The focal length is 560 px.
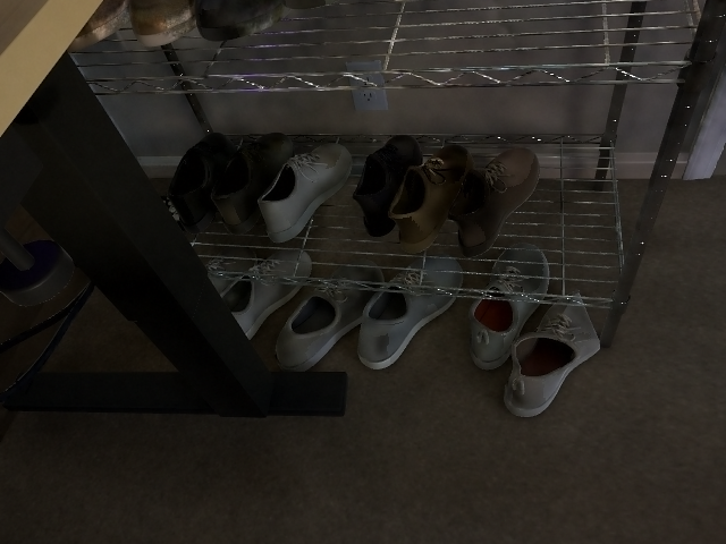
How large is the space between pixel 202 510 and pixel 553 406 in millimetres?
628

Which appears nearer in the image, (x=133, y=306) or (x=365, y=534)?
(x=133, y=306)

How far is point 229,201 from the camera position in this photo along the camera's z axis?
1.072m

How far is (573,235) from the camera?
1.181 metres

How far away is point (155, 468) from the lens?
1022mm

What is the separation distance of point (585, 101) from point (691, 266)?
1.262 feet

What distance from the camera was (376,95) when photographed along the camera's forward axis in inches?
47.19

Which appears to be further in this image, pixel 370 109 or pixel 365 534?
pixel 370 109

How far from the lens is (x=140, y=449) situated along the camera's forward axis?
3.447 feet

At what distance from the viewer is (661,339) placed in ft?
3.308

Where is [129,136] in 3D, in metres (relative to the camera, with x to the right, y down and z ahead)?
(-0.598, -0.348, 1.440)

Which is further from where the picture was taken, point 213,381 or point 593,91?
point 593,91

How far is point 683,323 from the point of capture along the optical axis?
40.15 inches

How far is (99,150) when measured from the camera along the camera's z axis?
0.562 meters

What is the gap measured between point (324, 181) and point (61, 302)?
711 millimetres

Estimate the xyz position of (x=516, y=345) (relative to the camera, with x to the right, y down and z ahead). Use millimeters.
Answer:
(261, 124, 953)

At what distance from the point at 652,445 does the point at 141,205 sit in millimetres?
842
